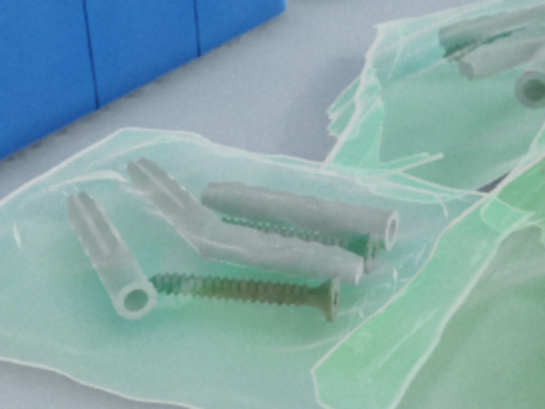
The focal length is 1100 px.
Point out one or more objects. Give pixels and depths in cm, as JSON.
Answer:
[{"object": "filled green bag", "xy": [542, 54], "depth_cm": 15.7}]

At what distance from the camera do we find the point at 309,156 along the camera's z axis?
18.4 cm

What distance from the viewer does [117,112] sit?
20.1 centimetres

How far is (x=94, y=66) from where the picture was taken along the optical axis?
0.195 m

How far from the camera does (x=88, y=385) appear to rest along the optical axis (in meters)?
0.136

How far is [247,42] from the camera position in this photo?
0.227 m

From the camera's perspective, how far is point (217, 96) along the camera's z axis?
205mm

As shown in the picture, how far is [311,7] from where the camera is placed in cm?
24.2

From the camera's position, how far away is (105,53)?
0.646ft
